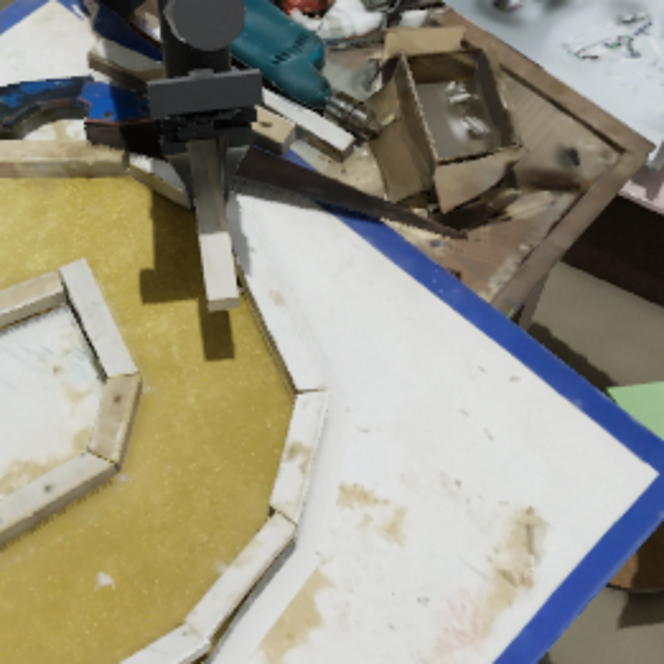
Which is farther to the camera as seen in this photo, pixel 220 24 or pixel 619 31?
pixel 619 31

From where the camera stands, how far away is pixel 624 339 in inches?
79.27

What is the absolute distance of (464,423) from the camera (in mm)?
1239

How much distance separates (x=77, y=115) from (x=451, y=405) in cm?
48.0

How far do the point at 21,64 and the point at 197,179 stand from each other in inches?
12.06

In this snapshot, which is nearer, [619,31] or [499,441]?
[499,441]

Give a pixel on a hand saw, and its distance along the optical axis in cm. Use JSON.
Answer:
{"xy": [110, 110], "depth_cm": 133.7}

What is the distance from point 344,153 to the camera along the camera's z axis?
142.0cm

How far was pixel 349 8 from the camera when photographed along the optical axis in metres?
1.48

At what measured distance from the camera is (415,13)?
1.49 meters

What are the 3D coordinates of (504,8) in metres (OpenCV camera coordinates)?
(0.232, -0.436, 1.849)

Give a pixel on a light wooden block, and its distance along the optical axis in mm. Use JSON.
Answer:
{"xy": [212, 263], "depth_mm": 1184}

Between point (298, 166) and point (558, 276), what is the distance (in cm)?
81.3

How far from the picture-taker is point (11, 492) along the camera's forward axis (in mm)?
1188

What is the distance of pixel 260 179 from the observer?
132.0cm

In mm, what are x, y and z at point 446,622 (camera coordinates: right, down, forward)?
(94, 240, 1158)

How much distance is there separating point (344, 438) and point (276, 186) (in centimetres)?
26.0

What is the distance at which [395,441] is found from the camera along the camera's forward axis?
122.8cm
